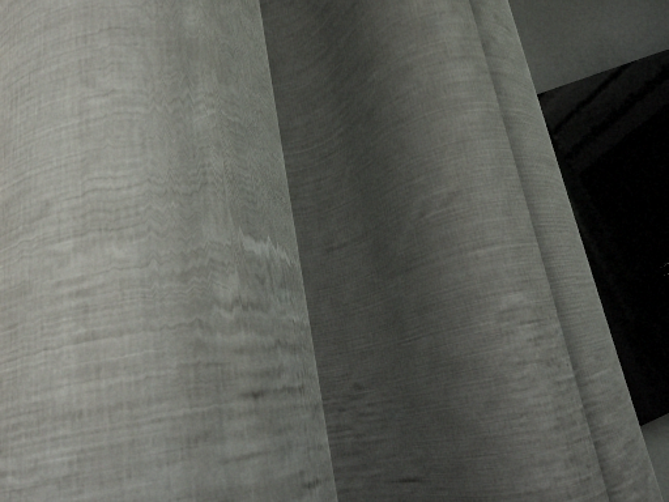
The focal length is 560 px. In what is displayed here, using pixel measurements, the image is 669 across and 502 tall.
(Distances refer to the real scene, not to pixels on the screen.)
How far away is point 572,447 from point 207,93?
0.619 feet

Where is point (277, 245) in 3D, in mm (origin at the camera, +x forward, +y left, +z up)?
(135, 14, 1)

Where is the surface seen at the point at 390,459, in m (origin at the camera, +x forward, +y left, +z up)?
(0.261, -0.026, -0.097)

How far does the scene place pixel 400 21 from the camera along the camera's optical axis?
26.8 cm

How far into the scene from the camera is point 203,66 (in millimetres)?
135

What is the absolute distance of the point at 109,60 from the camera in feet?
0.421

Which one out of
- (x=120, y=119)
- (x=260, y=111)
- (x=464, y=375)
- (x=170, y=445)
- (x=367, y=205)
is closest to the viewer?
(x=170, y=445)

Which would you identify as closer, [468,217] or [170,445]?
[170,445]

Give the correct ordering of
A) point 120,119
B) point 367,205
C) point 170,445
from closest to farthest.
point 170,445
point 120,119
point 367,205

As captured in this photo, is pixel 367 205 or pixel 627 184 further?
pixel 627 184

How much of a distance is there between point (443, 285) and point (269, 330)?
13.4 cm

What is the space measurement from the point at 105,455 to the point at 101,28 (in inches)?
3.74

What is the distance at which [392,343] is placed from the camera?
0.867ft

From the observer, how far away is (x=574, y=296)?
0.255 m

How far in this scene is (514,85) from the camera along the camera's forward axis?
0.284 m

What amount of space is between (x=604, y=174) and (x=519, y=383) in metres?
1.470

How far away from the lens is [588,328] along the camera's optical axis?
0.253m

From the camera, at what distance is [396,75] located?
26.6 cm

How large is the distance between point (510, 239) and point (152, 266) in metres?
0.167

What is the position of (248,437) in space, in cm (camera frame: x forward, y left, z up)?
(10.9, 1.7, -3.6)

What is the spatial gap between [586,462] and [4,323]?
0.681 feet

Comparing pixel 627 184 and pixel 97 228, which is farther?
pixel 627 184

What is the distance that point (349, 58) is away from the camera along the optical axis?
0.294 m
